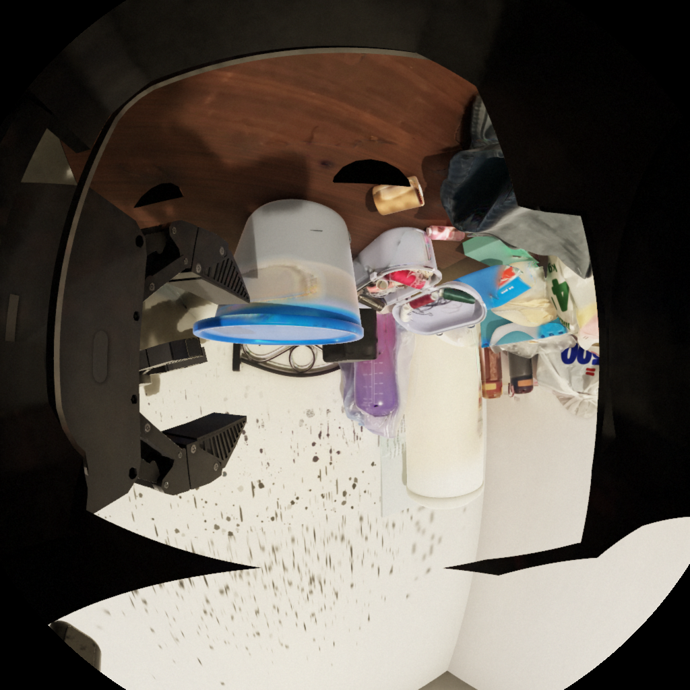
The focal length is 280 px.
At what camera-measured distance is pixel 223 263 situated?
14.9cm

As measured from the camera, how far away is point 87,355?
0.157 ft

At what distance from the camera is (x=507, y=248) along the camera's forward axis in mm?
350

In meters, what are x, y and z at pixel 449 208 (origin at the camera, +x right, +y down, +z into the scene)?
(0.100, -0.131, 0.236)

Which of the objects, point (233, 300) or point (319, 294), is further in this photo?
point (319, 294)

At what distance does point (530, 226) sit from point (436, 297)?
23.9 centimetres

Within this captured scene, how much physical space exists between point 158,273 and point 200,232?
0.132 feet

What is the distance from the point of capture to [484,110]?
0.141 metres

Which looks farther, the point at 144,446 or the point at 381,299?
the point at 381,299

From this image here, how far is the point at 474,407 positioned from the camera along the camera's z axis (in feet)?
2.046

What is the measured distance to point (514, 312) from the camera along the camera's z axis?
0.450 meters

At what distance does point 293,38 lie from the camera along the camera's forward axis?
1.7 centimetres

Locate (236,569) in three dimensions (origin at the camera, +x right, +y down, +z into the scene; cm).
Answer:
(-0.6, 1.3, 1.1)

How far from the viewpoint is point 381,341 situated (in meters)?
0.610

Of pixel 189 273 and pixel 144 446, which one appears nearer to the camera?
pixel 144 446

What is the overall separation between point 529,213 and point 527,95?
0.243 meters

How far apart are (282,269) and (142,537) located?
25.7cm

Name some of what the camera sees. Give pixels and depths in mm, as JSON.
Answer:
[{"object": "crumpled plastic bag", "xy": [551, 337], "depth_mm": 514}, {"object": "pink thread spool", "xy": [445, 232], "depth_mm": 337}]
